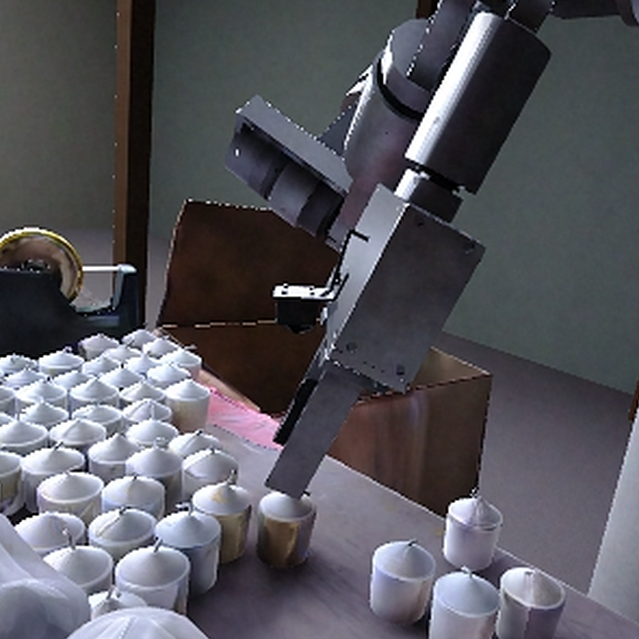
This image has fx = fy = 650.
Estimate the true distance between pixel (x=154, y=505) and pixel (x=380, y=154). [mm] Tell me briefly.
That's roughly 285 millimeters.

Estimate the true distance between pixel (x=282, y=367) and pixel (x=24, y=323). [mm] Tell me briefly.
That's roughly 473 millimeters.

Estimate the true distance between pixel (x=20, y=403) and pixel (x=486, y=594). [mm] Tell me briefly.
That's roughly 397 millimeters.

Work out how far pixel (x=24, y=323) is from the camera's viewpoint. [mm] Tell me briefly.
Looks like 711 millimeters.

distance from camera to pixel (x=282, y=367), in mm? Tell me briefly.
Estimated at 1110 millimeters.

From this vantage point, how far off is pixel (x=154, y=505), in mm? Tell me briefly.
419 millimeters or so.

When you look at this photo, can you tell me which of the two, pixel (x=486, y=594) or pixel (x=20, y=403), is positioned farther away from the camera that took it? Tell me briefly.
I'd go with pixel (x=20, y=403).

